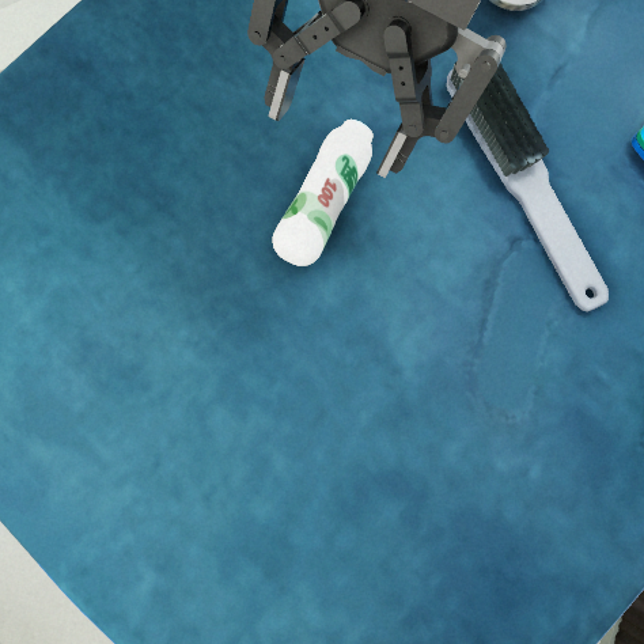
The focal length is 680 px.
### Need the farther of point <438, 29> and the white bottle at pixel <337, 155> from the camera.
The white bottle at pixel <337, 155>

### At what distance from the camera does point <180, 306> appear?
~19.4 in

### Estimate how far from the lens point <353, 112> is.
~20.4 in

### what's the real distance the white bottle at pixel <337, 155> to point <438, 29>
~5.4 in

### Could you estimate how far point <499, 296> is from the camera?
~19.8 in

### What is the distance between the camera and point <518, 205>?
~20.2 in

